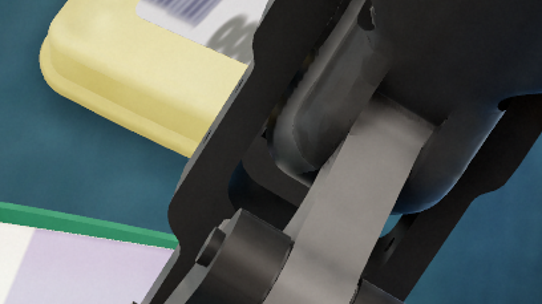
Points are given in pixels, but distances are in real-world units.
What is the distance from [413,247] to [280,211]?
0.02m

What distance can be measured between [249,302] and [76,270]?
129 millimetres

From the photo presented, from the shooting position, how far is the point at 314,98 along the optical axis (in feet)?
1.23

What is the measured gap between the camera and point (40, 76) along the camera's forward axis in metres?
0.63

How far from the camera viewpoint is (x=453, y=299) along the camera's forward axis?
0.57 meters

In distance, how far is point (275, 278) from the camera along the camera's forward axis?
35.9 centimetres

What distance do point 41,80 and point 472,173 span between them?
24.4 centimetres

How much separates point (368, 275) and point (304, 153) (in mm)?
33

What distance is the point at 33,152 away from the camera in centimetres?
61.7

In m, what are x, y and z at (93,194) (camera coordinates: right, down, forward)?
(-0.036, 0.009, 0.607)

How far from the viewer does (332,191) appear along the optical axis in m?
0.37

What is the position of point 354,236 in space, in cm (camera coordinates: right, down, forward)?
(1.0, 1.0, 36.5)

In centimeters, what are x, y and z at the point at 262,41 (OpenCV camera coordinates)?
(-0.1, -1.4, 39.4)

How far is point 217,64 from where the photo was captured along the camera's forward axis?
608mm

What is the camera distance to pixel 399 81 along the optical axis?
368 millimetres

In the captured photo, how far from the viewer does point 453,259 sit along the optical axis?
0.58 meters
